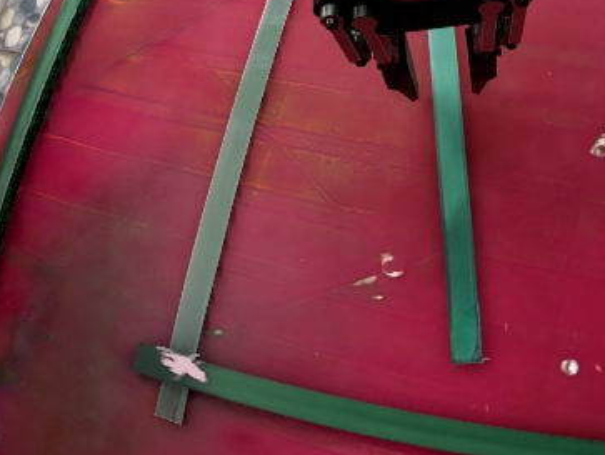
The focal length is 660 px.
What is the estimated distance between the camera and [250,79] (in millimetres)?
399

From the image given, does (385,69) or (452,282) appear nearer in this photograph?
(385,69)

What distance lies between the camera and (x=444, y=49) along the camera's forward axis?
368 millimetres

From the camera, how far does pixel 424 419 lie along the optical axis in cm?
31.8

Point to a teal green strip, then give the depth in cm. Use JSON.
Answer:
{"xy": [469, 310], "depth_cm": 32.8}

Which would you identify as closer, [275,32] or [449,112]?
[449,112]

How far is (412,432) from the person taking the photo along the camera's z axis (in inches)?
12.52

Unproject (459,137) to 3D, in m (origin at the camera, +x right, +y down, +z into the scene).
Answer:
(0.086, -0.049, 0.353)

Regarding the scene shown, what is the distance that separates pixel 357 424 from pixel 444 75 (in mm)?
199

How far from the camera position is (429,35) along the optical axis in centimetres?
37.3

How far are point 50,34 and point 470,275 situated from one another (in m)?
0.338

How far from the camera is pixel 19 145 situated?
0.426 meters

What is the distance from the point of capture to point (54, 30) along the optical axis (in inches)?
17.56

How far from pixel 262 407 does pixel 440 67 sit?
0.215 metres

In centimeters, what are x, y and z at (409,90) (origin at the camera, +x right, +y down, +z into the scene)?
(5.5, -7.1, 33.5)

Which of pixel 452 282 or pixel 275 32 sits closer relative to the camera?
pixel 452 282

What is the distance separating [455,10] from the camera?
0.839ft

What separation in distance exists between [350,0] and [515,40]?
0.249ft
